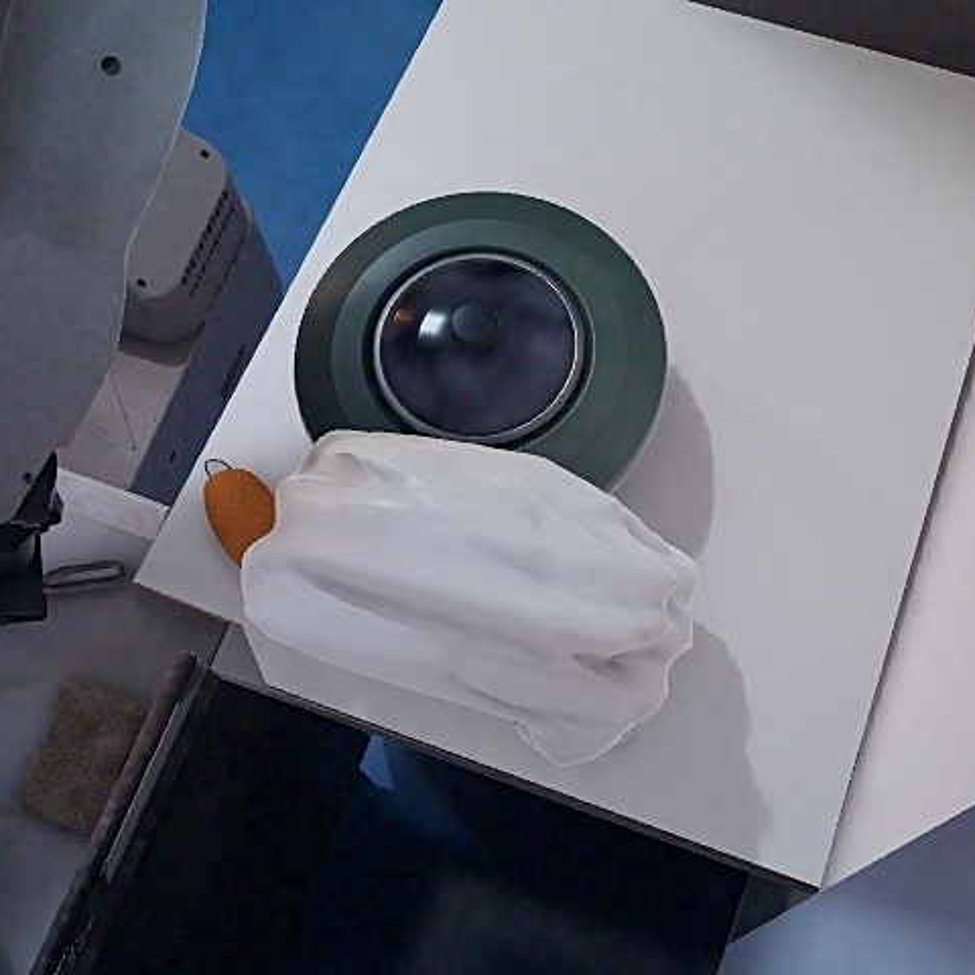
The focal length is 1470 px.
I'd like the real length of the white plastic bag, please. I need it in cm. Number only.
27.4
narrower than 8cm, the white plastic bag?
nope
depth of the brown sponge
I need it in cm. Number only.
105.4
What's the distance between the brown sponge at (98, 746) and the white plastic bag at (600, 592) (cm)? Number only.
40.9
